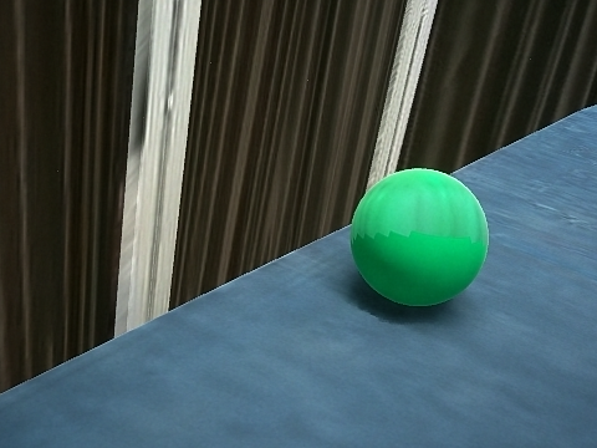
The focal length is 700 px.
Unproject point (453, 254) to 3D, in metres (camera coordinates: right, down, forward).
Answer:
(0.065, 0.013, 0.292)

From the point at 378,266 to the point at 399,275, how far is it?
0.01 metres

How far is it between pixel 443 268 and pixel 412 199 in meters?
0.03

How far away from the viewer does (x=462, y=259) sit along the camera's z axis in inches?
11.57

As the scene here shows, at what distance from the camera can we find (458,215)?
293mm

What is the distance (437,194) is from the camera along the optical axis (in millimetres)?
296

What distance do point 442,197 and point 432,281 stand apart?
0.04 meters

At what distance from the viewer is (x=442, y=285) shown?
29.7 centimetres

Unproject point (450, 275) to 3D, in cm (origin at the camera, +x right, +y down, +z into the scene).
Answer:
(6.5, 2.2, 29.5)

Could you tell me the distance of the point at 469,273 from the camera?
0.986ft

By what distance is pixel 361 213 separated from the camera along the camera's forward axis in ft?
1.02

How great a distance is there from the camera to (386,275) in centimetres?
30.0

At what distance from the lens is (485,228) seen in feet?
1.00

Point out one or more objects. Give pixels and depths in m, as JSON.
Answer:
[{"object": "green ball", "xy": [427, 223], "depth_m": 0.290}]
